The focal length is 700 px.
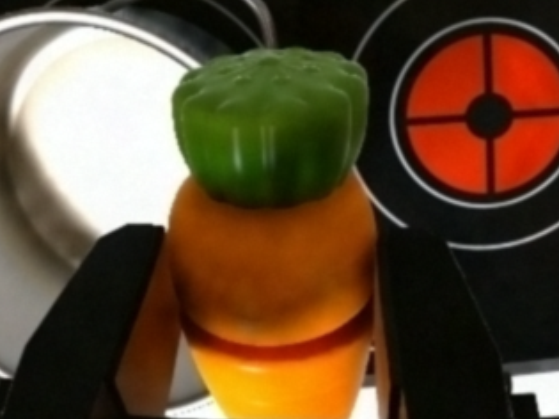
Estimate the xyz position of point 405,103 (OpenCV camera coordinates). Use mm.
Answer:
(38, -32, 206)

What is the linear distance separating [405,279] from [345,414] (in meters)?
0.040

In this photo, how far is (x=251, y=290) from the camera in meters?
0.107

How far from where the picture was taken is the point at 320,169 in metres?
0.103

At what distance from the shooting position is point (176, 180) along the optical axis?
22.4 cm

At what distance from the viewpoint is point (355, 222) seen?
0.365ft

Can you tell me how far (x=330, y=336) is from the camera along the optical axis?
0.385ft

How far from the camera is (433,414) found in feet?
0.278

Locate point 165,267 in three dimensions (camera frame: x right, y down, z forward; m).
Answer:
(-0.020, 0.010, 0.120)

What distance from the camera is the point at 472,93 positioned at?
20.2 centimetres

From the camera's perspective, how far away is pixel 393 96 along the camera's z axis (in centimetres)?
20.5

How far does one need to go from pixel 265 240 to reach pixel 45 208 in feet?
0.500

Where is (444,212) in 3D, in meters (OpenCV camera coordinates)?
(0.052, 0.001, 0.218)

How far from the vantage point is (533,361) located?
238mm
